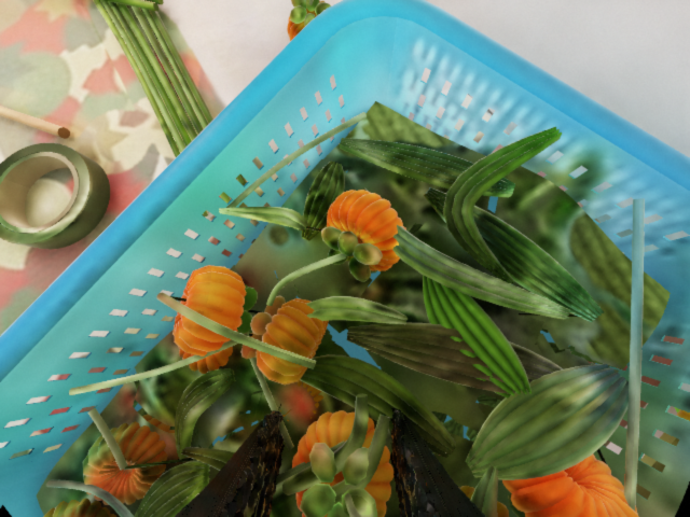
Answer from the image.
Operator: Estimate the camera's range to the leaf seen at [412, 165].
A: 116 mm
B: 16 mm
C: 60 mm
D: 31 mm
Robot: A
Operator: Distance of the green tape roll seen at [21, 176] from the lens?
A: 154 mm
B: 221 mm
C: 107 mm
Robot: A
Operator: Which is nearer to the camera, would you say: the thin green sticks seen at [188, 77] or point [512, 393]?
A: the thin green sticks seen at [188, 77]
B: point [512, 393]
Robot: B
Operator: distance camera point [370, 22]
A: 29 mm
B: 15 mm
C: 105 mm
D: 55 mm
Robot: C
Operator: Which one's further back, point [559, 516] or point [164, 32]?
A: point [164, 32]
B: point [559, 516]
Robot: A
Operator: depth from camera for point [311, 60]
A: 26 mm
B: 102 mm
C: 51 mm
Robot: B
Operator: What's the depth to point [291, 476]?
A: 87 mm
B: 160 mm
Robot: A
Operator: Please estimate how far point [311, 60] lies from the green tape roll seen at [21, 176].
A: 87 mm
B: 192 mm
C: 129 mm
Robot: B
